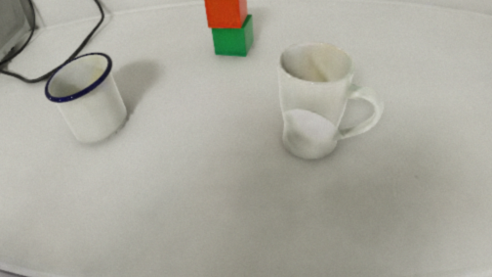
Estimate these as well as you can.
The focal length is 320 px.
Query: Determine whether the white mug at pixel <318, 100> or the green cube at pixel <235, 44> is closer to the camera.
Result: white mug
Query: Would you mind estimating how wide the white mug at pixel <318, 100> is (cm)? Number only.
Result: 9.2
